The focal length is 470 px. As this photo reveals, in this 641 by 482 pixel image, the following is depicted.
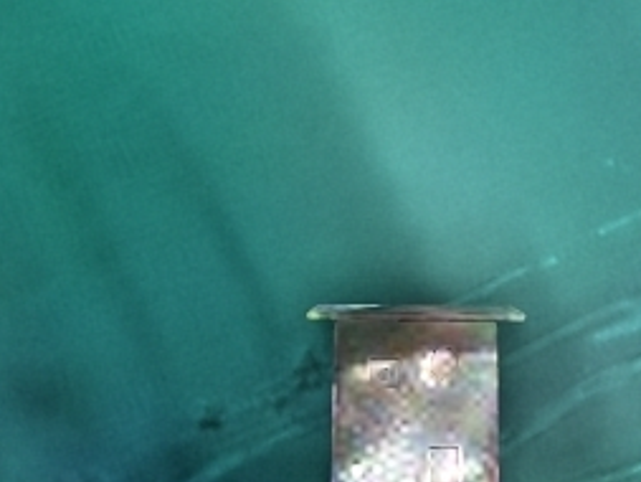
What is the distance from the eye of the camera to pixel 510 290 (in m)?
0.102

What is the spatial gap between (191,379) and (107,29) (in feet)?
0.278

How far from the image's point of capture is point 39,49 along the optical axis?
12.3 cm

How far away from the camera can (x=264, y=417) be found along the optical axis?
11.3 cm

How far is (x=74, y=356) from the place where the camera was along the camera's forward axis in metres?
0.121

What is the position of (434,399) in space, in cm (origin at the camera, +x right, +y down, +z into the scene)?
(2.5, 3.3, 9.7)

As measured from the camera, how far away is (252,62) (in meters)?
0.113

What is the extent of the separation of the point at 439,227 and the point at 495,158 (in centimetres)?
2.1

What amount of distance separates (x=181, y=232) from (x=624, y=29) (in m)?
0.115

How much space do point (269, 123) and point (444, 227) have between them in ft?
0.157

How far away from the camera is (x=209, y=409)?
11.5 cm

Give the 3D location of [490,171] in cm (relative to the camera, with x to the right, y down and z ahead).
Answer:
(4.0, -1.7, 10.2)

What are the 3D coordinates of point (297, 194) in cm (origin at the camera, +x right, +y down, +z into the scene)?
(-0.4, -1.2, 11.1)

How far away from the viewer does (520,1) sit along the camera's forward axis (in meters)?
0.101

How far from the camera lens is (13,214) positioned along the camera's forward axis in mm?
124

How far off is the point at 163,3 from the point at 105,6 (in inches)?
0.55

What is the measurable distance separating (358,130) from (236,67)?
3.3 cm

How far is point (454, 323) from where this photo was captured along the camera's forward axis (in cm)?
9.6
